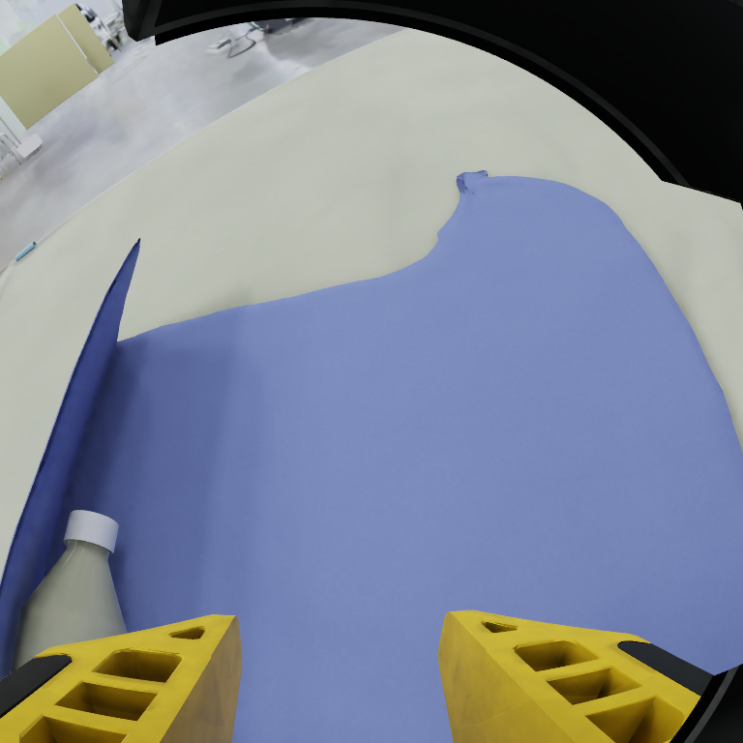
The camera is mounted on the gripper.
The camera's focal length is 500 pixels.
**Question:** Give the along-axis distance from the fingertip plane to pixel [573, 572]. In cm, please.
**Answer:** 9.9

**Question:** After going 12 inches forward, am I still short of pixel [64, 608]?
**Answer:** no

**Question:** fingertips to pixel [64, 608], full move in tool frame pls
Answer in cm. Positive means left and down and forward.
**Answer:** (+14.4, +11.1, +12.1)

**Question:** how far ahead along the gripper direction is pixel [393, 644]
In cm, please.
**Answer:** 10.4

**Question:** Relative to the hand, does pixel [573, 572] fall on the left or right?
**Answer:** right

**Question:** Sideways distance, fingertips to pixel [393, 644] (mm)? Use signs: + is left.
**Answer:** -33

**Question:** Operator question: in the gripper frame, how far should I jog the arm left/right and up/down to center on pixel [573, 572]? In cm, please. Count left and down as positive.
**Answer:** (-11.6, +6.8)

